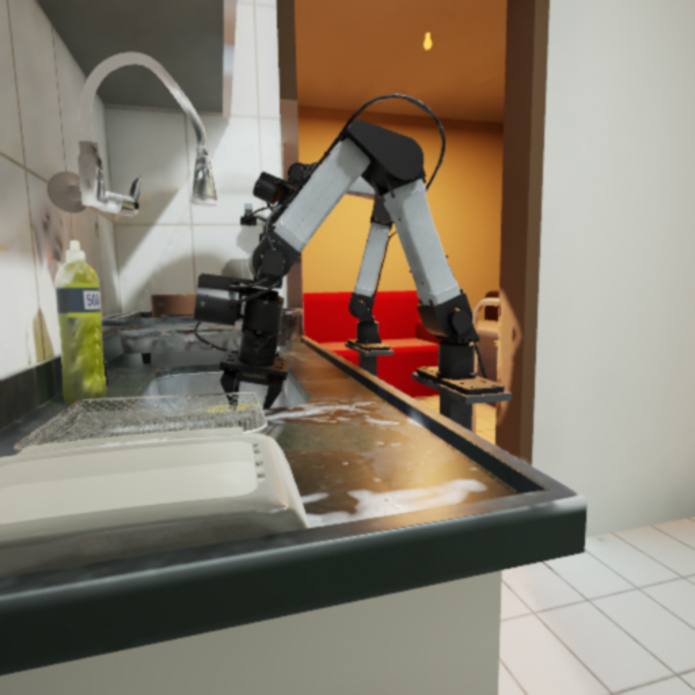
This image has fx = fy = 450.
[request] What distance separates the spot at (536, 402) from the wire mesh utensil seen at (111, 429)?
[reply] ~1.53m
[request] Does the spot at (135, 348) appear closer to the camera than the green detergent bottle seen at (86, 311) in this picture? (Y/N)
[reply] N
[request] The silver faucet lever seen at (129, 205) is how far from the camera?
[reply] ~0.77m
